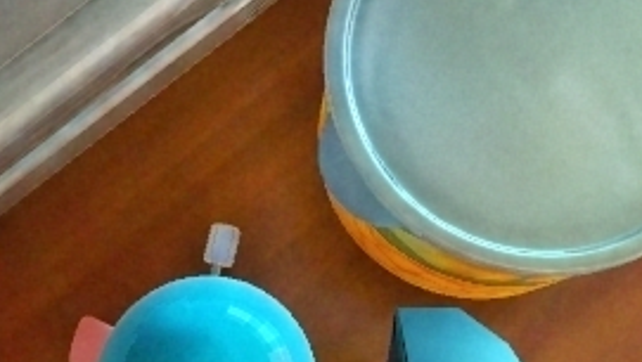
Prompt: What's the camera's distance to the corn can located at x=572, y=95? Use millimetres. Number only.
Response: 167

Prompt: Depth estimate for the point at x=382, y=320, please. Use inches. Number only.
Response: 8.3

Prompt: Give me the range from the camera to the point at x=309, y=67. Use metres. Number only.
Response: 0.219

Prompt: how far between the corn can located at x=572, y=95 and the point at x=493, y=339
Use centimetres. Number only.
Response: 5.8

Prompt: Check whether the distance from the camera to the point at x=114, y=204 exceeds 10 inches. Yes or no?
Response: no

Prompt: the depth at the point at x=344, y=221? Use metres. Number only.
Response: 0.208

